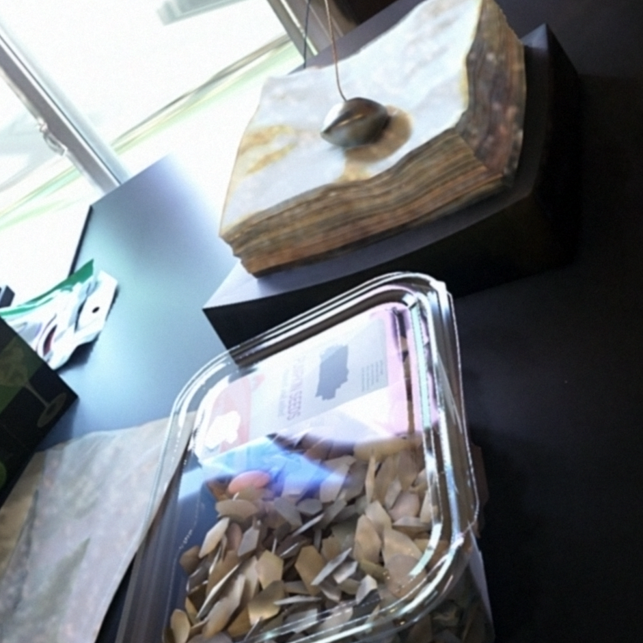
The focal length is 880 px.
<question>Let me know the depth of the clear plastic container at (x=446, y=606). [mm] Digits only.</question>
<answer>274</answer>
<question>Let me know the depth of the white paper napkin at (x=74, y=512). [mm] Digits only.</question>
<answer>529</answer>
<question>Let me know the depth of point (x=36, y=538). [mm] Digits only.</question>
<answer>530</answer>
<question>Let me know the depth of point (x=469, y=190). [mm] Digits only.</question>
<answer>463</answer>
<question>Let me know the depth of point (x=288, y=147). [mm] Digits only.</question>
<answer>544</answer>
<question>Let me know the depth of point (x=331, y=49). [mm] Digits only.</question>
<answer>989</answer>
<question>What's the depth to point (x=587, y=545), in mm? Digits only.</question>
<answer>321</answer>
